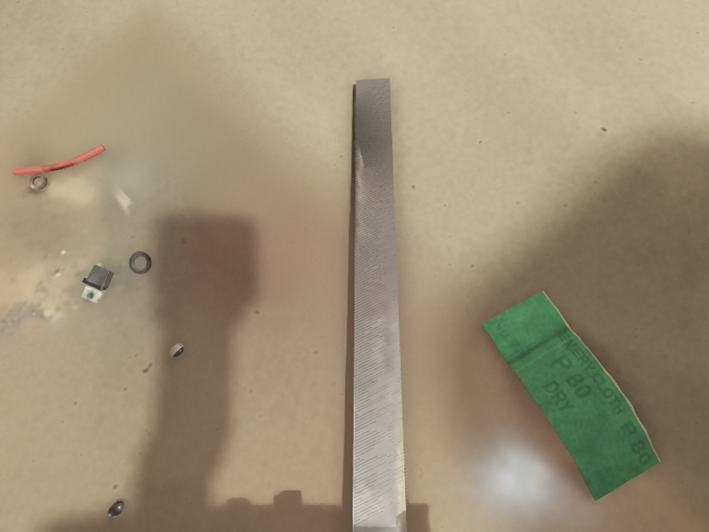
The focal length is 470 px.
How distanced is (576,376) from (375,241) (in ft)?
0.389

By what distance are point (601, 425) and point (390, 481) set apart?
10.3 centimetres

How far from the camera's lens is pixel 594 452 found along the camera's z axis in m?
0.219

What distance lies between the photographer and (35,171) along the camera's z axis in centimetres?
26.8

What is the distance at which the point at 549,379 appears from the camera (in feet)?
0.746

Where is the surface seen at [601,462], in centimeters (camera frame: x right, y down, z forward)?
(11.6, 9.2, 22.0)

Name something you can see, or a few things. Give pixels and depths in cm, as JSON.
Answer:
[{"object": "flat metal file", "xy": [372, 481], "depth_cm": 21.3}, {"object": "red wire", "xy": [54, 168], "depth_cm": 26.8}, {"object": "green sandpaper strip", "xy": [587, 413], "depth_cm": 22.1}, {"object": "small electrical component", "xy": [102, 282], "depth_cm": 25.0}]

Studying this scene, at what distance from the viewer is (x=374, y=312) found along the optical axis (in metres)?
0.234

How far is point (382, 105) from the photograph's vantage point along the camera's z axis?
0.266 meters

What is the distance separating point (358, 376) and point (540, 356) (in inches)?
3.60

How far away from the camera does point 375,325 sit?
0.232m

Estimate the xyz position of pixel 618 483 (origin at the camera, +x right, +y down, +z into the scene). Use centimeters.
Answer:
(12.6, 10.4, 22.2)

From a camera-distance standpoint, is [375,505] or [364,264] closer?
[375,505]

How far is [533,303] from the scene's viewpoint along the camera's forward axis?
0.244 metres

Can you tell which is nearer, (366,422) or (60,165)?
(366,422)

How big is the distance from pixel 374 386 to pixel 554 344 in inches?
3.68

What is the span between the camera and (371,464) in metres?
0.215
